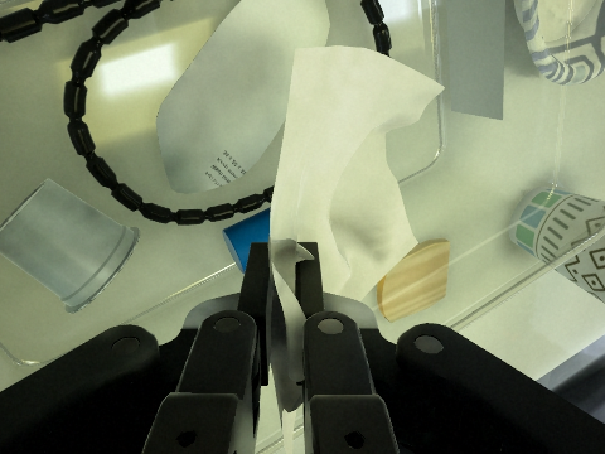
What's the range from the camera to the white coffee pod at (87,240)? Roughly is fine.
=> 19 cm
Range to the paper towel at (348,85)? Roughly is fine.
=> 11 cm
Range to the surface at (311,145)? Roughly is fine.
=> 11 cm
